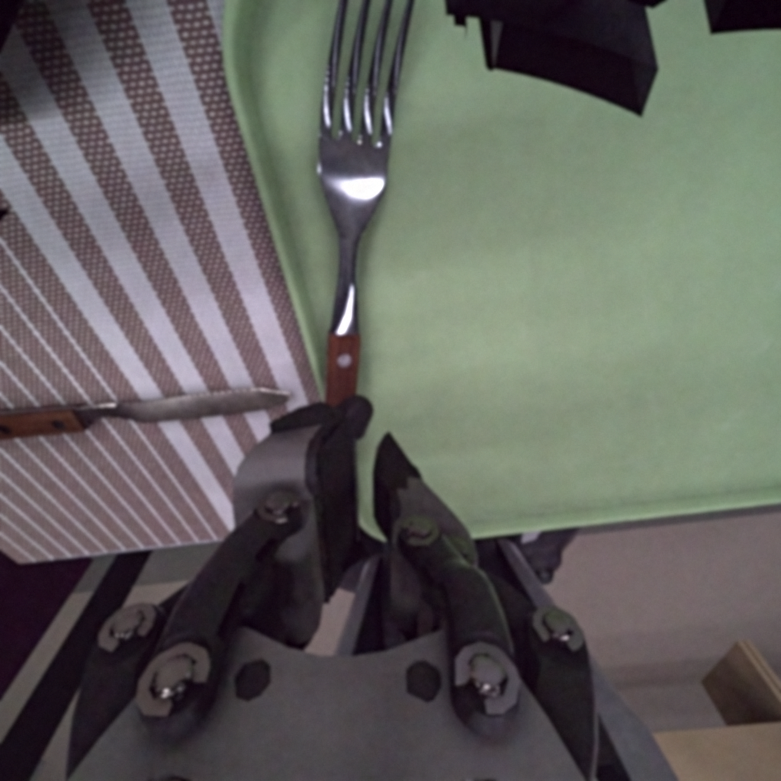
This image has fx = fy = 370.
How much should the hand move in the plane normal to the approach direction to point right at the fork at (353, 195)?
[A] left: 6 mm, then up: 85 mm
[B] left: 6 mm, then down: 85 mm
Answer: [A]
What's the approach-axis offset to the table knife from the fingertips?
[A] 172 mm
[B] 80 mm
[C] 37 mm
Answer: [C]
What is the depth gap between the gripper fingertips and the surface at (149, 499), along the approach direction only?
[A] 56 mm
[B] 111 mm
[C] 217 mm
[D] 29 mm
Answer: [A]
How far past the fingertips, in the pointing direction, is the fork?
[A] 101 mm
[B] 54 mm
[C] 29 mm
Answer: [C]
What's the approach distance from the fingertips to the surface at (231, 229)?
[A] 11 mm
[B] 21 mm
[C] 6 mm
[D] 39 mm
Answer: [D]
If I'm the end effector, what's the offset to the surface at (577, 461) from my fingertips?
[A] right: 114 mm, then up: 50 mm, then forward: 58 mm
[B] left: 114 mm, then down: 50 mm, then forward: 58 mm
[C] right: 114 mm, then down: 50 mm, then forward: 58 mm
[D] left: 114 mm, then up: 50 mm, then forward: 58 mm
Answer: [C]
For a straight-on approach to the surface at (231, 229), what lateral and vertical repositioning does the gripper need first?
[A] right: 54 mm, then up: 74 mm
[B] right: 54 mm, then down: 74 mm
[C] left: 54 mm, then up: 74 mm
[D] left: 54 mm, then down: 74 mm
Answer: [C]
